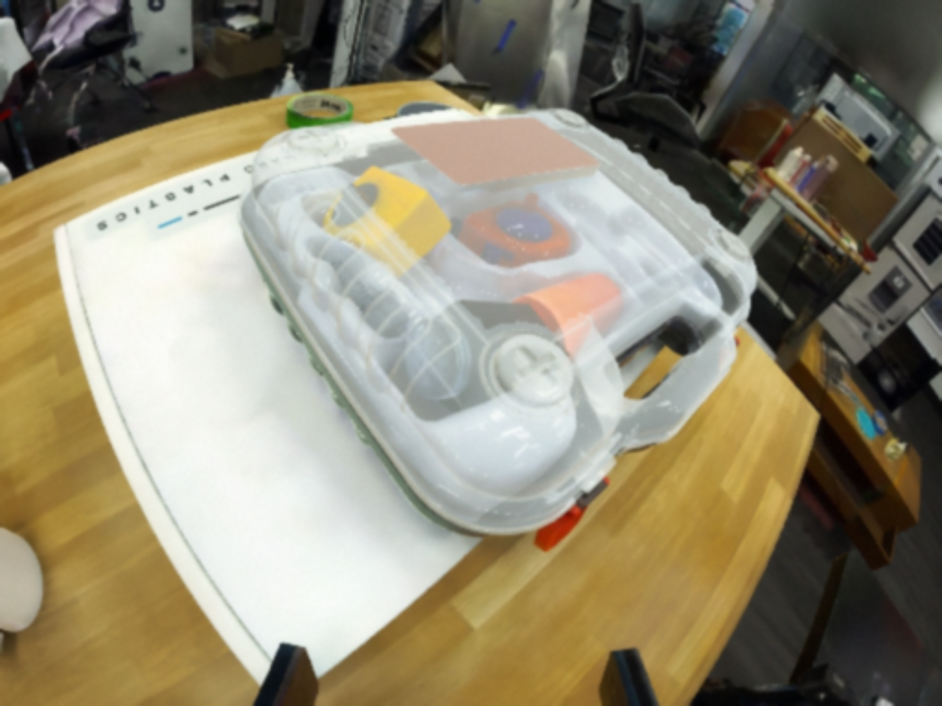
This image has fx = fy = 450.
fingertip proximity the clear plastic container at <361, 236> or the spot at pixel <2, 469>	the clear plastic container at <361, 236>
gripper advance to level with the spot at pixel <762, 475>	27.7 cm
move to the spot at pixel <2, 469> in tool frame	35.4 cm to the left, 2.3 cm down and 8.4 cm forward
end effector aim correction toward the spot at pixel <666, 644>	15.7 cm to the right and 17.6 cm down
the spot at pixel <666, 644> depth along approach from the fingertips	12.7 cm
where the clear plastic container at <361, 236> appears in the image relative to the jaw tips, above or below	above
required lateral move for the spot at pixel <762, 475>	right
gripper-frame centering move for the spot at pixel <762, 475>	32.3 cm to the right and 11.5 cm down
